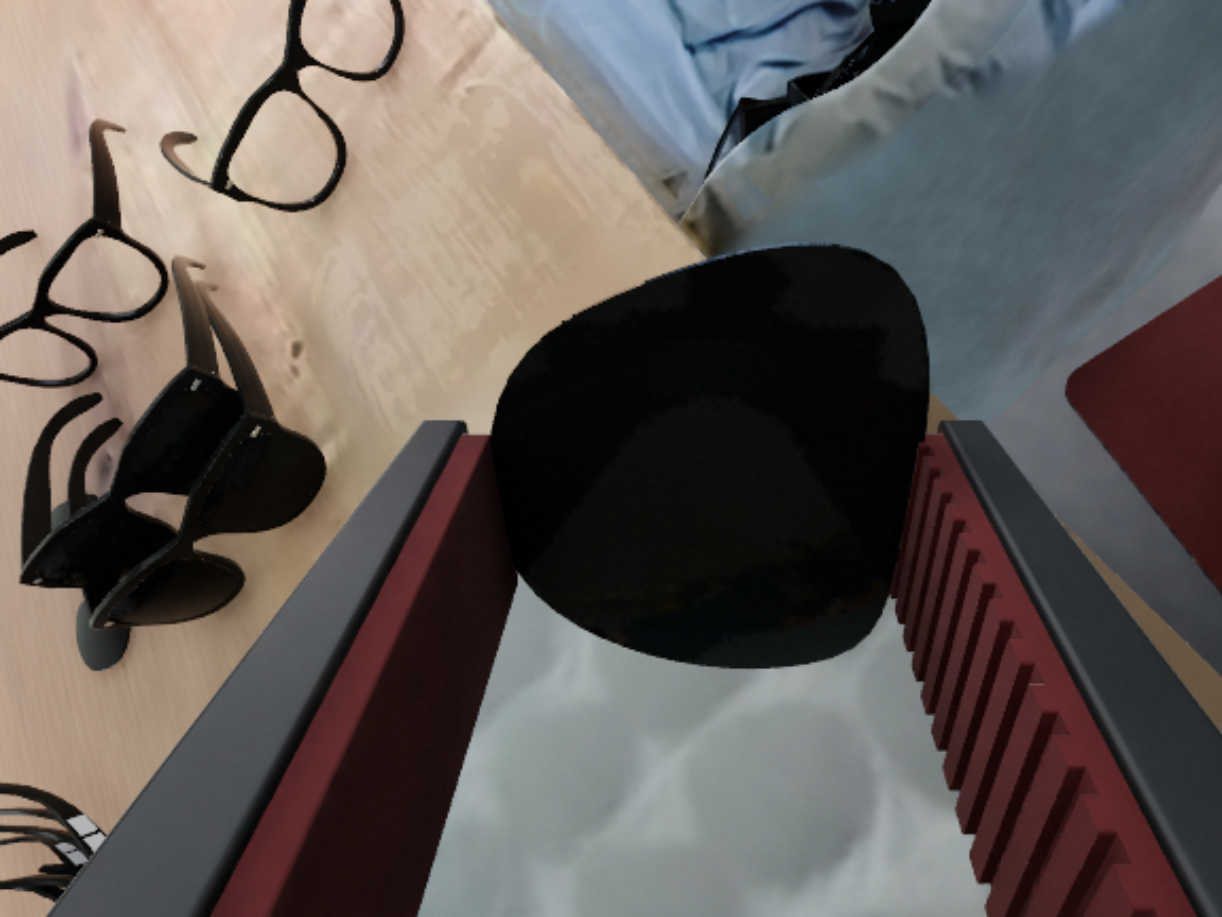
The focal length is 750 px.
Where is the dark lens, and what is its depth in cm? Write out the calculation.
Position in the image: (701, 497)
Edge pixels: (492, 455), (916, 455)
Size in pixels = 916 - 492 = 424 px
Real size: about 4.4 cm
Depth = focal length * real size / size in pixels = 750 * 4.4 / 424 = 7.8 cm
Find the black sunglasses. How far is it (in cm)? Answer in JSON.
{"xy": [194, 425], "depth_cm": 34.8}
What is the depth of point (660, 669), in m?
0.233
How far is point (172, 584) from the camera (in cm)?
36.9
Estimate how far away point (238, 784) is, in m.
0.043
